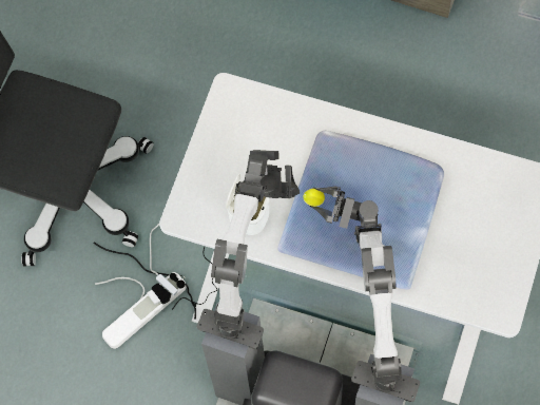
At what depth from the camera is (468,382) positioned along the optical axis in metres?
5.008

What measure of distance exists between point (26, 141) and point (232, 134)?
2.501 ft

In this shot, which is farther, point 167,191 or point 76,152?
point 167,191

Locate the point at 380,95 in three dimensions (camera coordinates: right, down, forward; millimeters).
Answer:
(426, -414, 5426)

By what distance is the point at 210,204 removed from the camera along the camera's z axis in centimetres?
454.2

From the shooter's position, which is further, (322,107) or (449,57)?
(449,57)

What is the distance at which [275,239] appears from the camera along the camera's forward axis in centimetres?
449.1

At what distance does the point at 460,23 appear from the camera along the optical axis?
5.529 meters

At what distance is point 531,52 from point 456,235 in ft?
4.217

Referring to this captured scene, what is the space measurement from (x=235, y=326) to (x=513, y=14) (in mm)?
2016

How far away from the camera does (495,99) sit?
540.6cm

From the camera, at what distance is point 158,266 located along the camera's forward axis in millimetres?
5199

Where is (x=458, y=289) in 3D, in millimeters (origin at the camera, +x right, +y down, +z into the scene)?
(592, 274, 4414)

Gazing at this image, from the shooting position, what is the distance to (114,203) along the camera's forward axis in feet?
17.373

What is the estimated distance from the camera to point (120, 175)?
533.5cm

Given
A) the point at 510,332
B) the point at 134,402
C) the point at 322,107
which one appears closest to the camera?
the point at 510,332

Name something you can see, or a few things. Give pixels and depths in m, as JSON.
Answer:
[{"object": "power strip", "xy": [173, 290], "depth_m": 5.101}, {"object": "office chair", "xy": [52, 117], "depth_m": 4.907}, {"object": "yellow lemon", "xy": [311, 194], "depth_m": 4.337}]

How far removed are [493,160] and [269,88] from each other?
777 mm
